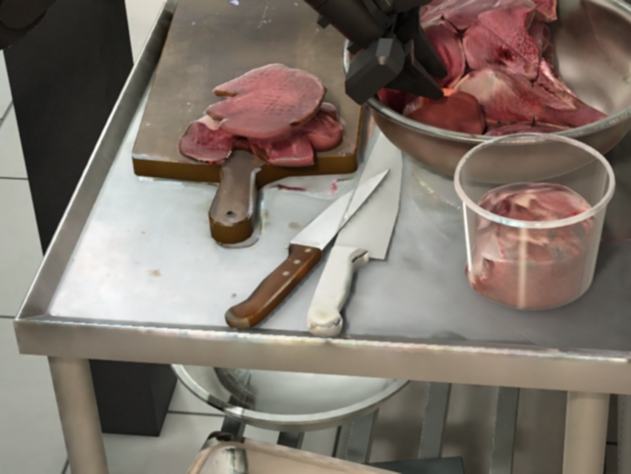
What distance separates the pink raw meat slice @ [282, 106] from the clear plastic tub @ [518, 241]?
1.1 feet
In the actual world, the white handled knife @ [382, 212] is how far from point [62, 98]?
2.6 feet
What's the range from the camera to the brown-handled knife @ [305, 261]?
4.9 feet
